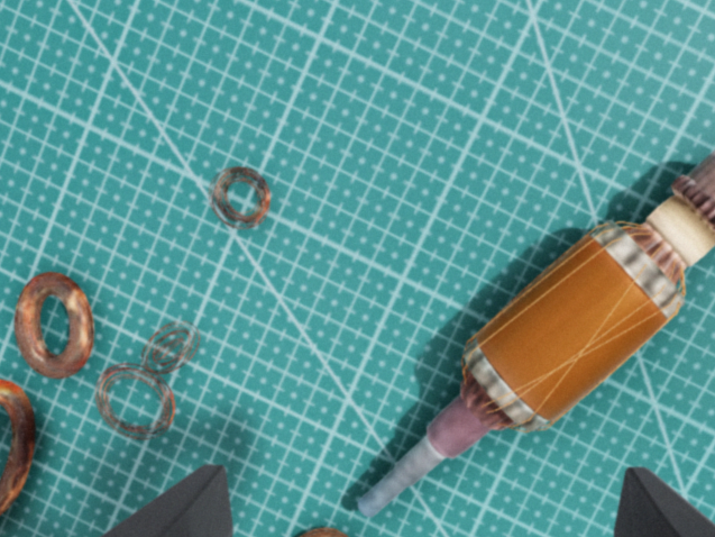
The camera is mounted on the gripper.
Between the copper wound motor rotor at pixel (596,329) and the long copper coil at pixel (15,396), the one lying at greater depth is the long copper coil.
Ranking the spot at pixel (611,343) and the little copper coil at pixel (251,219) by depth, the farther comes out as the little copper coil at pixel (251,219).
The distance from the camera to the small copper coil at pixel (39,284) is 10.1 inches.
